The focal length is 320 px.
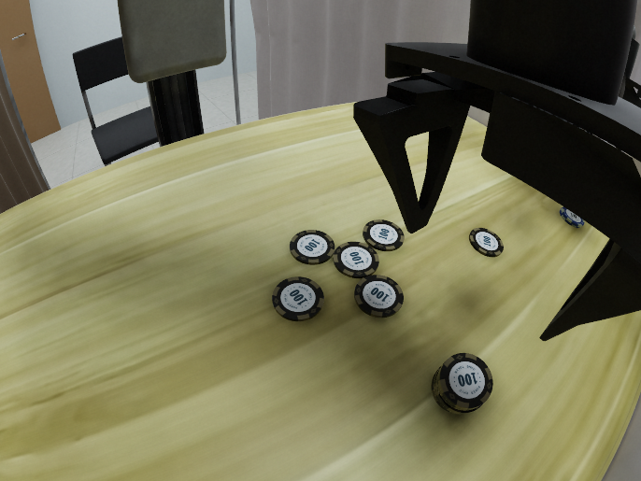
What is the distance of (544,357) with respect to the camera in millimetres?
209

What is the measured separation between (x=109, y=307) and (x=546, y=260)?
431 millimetres

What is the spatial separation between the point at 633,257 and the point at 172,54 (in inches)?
21.59

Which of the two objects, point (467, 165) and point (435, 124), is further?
point (467, 165)

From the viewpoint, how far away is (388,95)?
0.443 feet

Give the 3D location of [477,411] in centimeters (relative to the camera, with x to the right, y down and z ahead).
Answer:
(11.0, 11.9, 18.1)

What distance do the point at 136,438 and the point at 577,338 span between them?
14.49 inches

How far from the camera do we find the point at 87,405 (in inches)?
6.36

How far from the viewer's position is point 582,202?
0.062 m

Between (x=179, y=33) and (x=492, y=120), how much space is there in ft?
1.617

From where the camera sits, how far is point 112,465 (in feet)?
0.450

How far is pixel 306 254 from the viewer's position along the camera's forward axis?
0.273m

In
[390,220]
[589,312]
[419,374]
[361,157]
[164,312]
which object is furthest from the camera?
[361,157]

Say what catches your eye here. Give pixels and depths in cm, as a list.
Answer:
- black chip (298, 300): 23.9 cm

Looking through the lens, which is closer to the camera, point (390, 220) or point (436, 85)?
point (436, 85)

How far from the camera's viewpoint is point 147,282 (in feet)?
0.798

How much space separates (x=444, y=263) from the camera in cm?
27.8

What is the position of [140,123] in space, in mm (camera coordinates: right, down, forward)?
(-734, -478, 1096)
